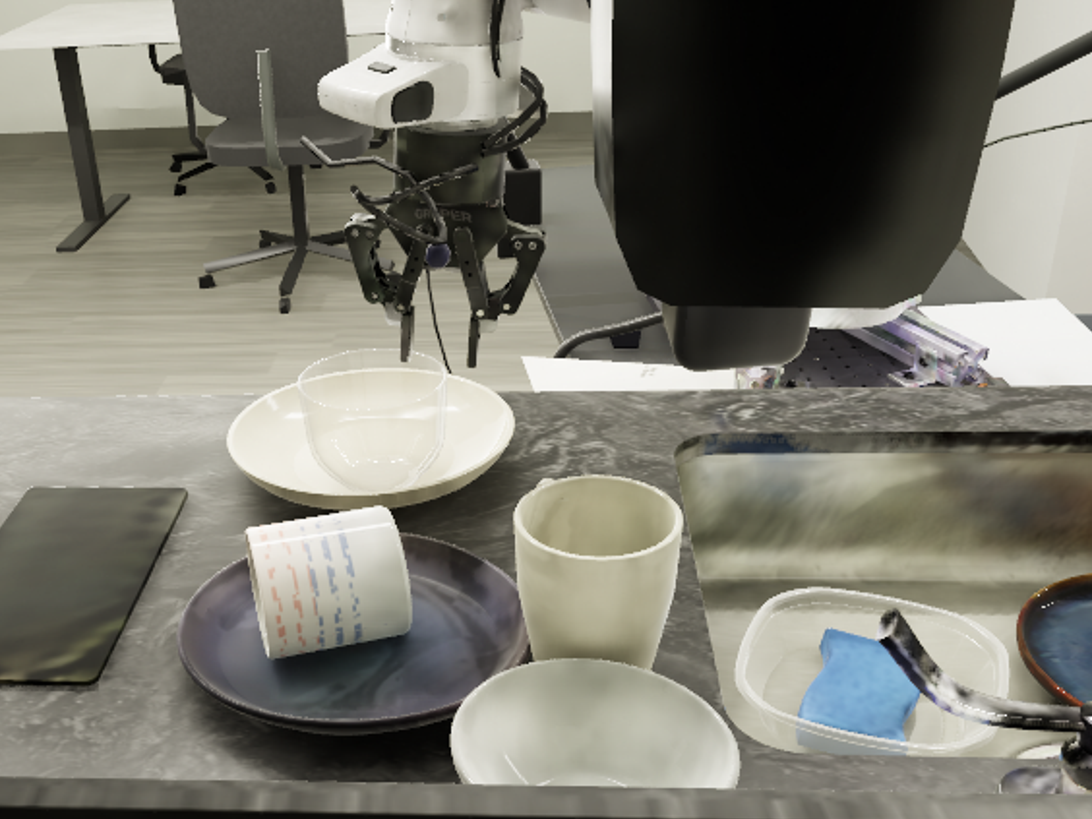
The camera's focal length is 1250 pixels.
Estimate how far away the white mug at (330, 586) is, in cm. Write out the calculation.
True size ~ 7.9 cm
Edge pixels: (319, 517), (341, 646)
Apparent size = sqrt((341 - 319)**2 + (646 - 517)**2) = 131 px
Depth = focal length * true size / apparent size = 1250 * 7.9 / 131 = 75.4 cm
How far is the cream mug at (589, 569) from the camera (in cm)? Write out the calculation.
True size ~ 8.7 cm
Edge pixels: (517, 564), (675, 577)
Apparent size = sqrt((675 - 517)**2 + (577 - 564)**2) = 159 px
Depth = focal length * true size / apparent size = 1250 * 8.7 / 159 = 68.4 cm
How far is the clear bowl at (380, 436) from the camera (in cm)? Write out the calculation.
True size ~ 10.3 cm
Edge pixels: (304, 420), (444, 420)
Apparent size = 444 - 304 = 140 px
Depth = focal length * true size / apparent size = 1250 * 10.3 / 140 = 92.0 cm
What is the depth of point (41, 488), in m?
0.992
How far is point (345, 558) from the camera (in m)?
0.738
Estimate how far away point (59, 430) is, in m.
1.097
